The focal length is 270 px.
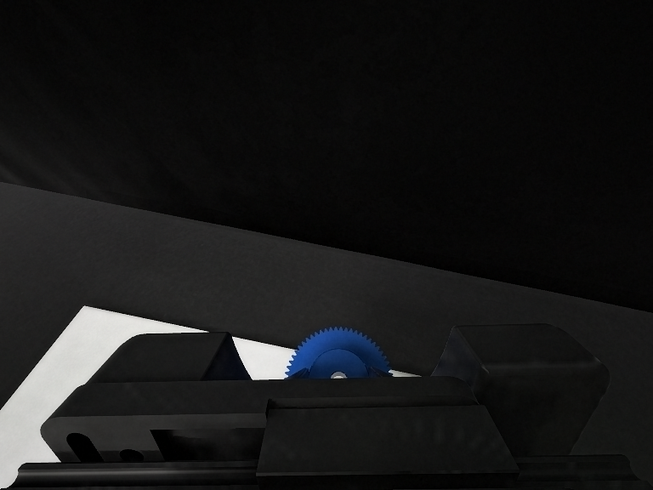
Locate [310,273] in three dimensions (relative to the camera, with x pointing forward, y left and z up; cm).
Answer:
(29.8, 1.7, -3.1)

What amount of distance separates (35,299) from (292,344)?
0.923 feet

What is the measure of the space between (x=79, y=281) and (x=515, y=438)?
39.7cm

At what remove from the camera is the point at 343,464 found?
0.101ft

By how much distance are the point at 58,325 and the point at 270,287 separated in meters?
0.210

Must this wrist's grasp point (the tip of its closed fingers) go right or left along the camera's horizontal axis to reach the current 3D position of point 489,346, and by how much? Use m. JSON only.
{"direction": "right", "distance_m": 0.021}

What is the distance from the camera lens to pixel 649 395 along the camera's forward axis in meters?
0.219

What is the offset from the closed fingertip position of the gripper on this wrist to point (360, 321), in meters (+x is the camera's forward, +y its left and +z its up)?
(0.112, -0.027, -0.003)

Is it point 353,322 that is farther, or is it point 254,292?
point 254,292

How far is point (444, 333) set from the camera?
25.4cm

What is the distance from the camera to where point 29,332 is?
267 millimetres

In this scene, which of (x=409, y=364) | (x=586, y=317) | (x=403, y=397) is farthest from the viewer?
(x=586, y=317)

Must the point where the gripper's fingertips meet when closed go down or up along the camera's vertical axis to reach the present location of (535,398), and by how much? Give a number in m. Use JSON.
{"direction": "up", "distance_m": 0.047}

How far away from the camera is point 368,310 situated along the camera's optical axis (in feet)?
0.885

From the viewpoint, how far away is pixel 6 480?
7.64 inches

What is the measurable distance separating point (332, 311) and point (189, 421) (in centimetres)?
23.9

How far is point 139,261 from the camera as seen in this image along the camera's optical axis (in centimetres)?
31.5

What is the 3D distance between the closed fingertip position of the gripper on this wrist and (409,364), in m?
0.114

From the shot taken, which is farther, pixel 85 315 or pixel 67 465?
pixel 85 315

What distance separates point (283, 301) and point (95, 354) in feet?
0.564

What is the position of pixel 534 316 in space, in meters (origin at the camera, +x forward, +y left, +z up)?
(0.261, -0.199, -0.068)

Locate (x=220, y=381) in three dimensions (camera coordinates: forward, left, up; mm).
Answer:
(40, 15, -20)

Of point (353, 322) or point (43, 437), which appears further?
point (353, 322)

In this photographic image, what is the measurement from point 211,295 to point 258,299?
51mm

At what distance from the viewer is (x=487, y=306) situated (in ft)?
0.881

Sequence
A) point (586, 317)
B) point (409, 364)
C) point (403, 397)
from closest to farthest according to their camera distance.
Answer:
point (403, 397)
point (409, 364)
point (586, 317)

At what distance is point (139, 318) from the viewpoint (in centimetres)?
26.6
